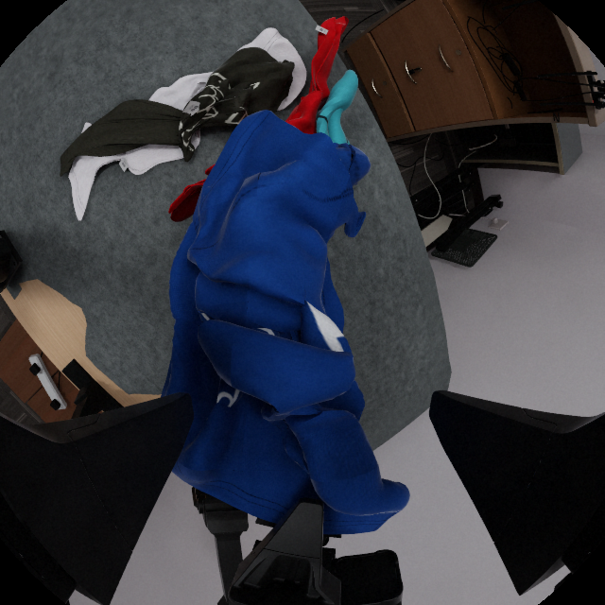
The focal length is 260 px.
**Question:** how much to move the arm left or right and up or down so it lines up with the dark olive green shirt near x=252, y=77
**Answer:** left: 6.1 centimetres; up: 28.0 centimetres

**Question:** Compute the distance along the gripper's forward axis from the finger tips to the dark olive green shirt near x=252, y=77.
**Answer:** 16.6 centimetres

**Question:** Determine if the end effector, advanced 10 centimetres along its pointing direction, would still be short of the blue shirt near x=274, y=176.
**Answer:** no

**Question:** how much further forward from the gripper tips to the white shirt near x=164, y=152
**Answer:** 18.6 centimetres

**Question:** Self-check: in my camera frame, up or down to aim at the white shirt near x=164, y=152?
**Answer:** up

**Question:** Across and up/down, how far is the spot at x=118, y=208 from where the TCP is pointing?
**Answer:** left: 23.0 centimetres; up: 13.6 centimetres

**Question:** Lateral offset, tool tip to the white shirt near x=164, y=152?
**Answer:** left: 16.9 centimetres

